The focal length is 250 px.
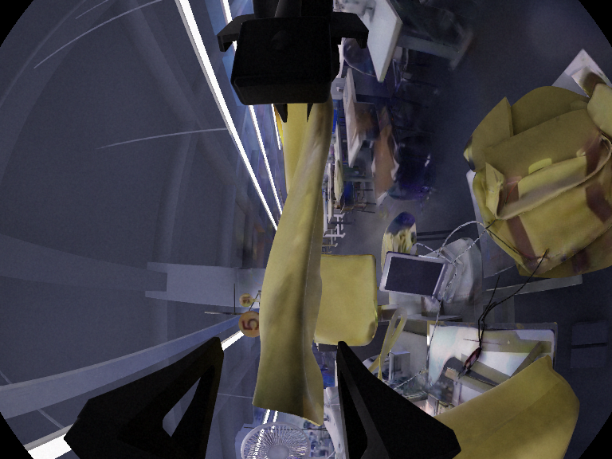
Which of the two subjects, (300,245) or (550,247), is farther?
(550,247)

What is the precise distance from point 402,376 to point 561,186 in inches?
30.44

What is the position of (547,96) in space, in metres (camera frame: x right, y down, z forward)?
(0.702, -0.389, 0.387)

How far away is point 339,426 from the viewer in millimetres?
617

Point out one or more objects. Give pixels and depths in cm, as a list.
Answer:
- tote handle strap (382,358): 31.5 cm
- tablet control screen (409,275): 74.5 cm
- flat yellow bag (294,356): 8.6 cm
- white desk fan (272,446): 48.2 cm

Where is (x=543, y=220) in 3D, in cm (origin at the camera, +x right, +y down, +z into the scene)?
(58.7, -2.3, 40.6)

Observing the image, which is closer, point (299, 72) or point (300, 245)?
point (299, 72)

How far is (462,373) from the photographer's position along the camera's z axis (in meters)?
0.416

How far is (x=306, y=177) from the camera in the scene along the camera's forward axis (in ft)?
0.442

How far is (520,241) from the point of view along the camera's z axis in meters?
0.479

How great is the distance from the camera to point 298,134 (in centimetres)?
30.5

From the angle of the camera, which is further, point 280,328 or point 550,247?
point 550,247

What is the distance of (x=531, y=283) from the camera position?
909 mm

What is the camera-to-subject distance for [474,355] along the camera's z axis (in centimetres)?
39.0

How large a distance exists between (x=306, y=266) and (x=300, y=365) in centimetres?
4.3

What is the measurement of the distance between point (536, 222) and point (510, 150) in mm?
226

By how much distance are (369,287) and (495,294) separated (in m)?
0.654

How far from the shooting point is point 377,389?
2.59 inches
